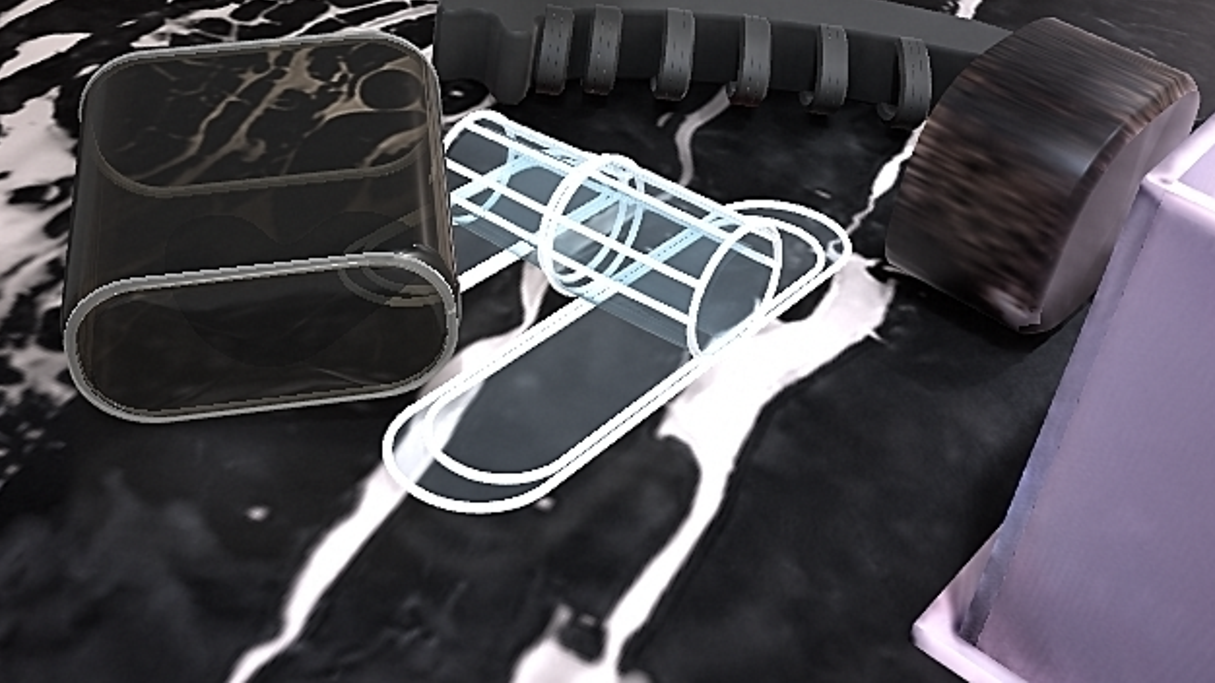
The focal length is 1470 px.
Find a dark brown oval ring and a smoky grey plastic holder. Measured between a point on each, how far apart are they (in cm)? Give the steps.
Dark brown oval ring: at (1025, 185), depth ≈ 18.0 cm
Smoky grey plastic holder: at (344, 255), depth ≈ 15.6 cm
Difference across the image ≈ 8.1 cm
Depth difference = 18.0 - 15.6 = 2.4 cm
Distance = √(difference across the image² + depth difference²) = √(8.1² + 2.4²) = 8.4 cm
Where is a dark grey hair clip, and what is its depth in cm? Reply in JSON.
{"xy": [526, 18], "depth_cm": 22.9}
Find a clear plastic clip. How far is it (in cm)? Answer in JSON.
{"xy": [668, 243], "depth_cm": 17.3}
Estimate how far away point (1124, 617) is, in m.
0.14
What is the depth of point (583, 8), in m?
0.23
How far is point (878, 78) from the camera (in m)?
0.24
